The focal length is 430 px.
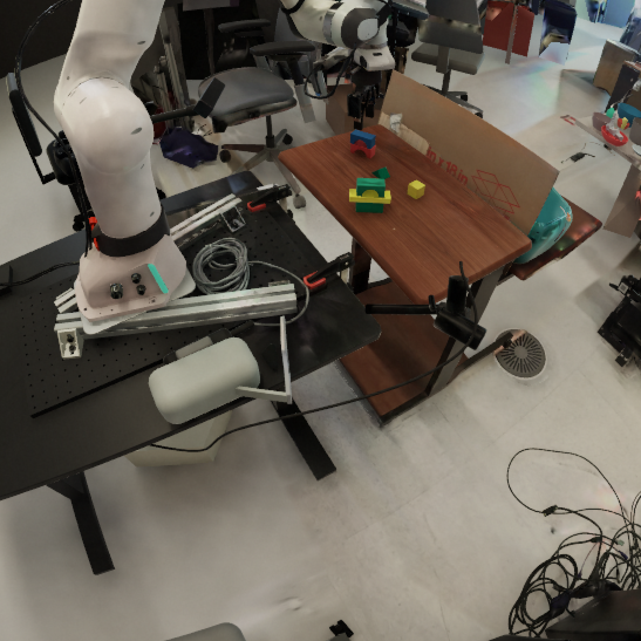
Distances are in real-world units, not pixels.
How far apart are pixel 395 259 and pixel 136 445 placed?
1.924 feet

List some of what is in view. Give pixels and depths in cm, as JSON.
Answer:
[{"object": "rounded off-white case", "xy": [227, 377], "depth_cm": 62.7}, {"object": "grey chair", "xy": [263, 95], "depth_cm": 167.4}, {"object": "cardboard panel", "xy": [530, 181], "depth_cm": 85.4}]

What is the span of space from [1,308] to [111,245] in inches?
16.47

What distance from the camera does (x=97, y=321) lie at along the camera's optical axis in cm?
70.3

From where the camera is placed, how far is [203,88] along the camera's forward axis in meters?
1.803

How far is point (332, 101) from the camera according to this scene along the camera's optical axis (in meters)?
2.418

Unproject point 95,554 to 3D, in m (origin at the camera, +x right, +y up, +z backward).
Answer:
(-0.672, -0.749, -1.080)

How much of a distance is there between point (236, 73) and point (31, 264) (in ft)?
4.936

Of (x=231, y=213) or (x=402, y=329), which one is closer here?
(x=231, y=213)

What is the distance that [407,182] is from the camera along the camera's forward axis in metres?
1.001

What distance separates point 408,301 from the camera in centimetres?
167.5

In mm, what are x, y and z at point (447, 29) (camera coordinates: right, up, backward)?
(798, 1708, -2097)

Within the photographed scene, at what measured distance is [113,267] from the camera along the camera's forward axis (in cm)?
65.2

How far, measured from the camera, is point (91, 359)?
70.6 centimetres

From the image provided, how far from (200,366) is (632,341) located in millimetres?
1722

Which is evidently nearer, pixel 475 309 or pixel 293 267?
pixel 475 309

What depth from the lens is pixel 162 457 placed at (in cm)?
125.1

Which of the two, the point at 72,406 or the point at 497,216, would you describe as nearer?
the point at 72,406
